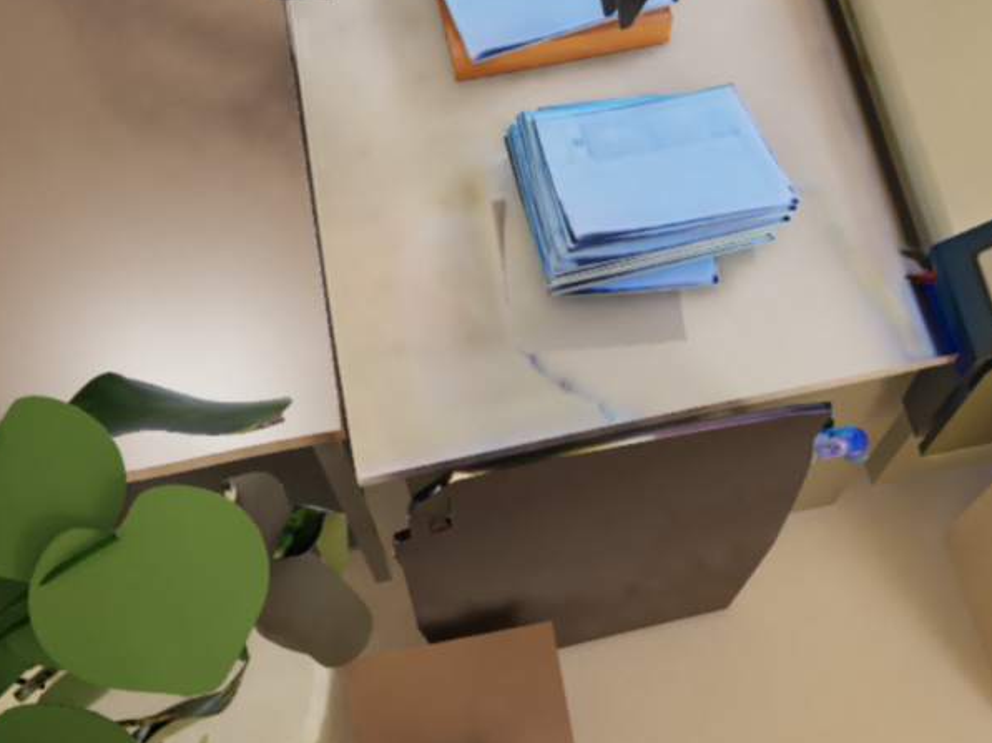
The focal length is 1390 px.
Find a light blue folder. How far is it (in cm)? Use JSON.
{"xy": [628, 165], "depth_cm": 176.4}
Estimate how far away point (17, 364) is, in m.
1.719
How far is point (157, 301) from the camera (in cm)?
176.5
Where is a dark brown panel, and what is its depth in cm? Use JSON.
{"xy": [605, 509], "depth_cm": 170.6}
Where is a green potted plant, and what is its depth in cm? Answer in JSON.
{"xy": [185, 612], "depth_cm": 113.2}
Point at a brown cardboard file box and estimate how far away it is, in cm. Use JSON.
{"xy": [529, 57], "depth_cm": 191.8}
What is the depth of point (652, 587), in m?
2.189
